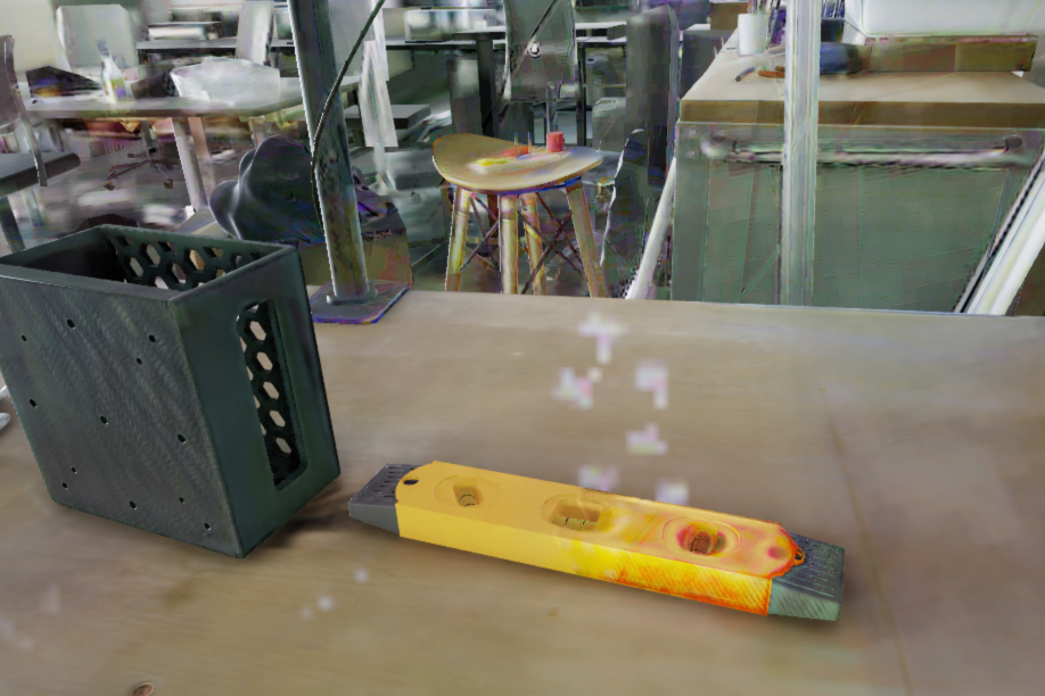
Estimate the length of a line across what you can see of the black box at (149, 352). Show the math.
Real span ≈ 17.0 cm
Edge pixels: (125, 226), (185, 542)
Apparent span = √((185 - 125)² + (542 - 226)²) = 322 px
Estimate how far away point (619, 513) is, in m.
0.376
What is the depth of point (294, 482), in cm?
40.9
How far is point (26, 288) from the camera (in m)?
0.355
